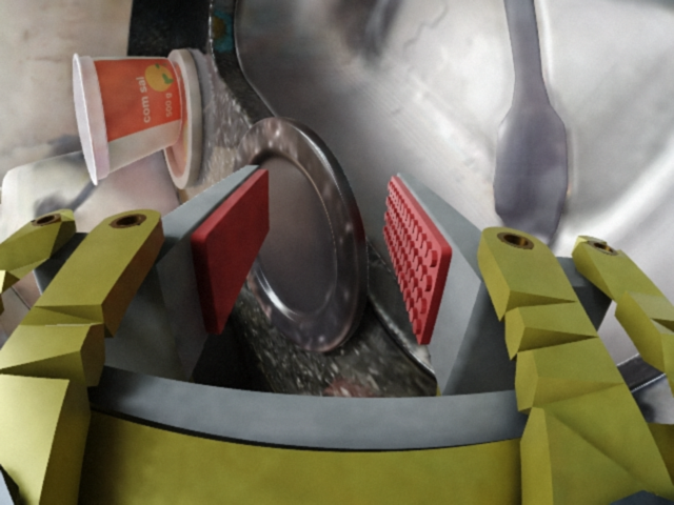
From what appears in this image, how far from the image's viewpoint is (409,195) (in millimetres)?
83

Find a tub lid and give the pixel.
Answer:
[189, 168]

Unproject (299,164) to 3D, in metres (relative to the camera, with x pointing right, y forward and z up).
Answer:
(-0.015, 0.128, 0.035)

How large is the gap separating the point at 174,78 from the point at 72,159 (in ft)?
0.560

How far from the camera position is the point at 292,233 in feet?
0.486

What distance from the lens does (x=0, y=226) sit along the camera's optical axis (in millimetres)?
208

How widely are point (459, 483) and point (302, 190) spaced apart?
125mm

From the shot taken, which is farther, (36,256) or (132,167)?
(132,167)

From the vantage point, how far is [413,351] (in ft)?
0.371

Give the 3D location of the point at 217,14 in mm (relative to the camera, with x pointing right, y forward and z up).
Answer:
(-83, 178, 165)

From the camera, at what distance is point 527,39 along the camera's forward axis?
13.7cm

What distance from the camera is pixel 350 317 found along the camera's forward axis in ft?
0.401

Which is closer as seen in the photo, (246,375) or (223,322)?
(223,322)

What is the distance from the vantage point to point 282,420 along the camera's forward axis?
0.073 feet

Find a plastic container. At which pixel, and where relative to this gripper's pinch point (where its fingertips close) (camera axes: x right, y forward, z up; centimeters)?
(110, 106), offset (-16.8, 8.6, 9.4)

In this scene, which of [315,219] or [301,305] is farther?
[301,305]

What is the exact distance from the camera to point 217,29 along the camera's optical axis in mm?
183

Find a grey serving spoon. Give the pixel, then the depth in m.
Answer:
(539, 172), 0.161 m

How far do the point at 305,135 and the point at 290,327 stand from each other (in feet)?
0.321
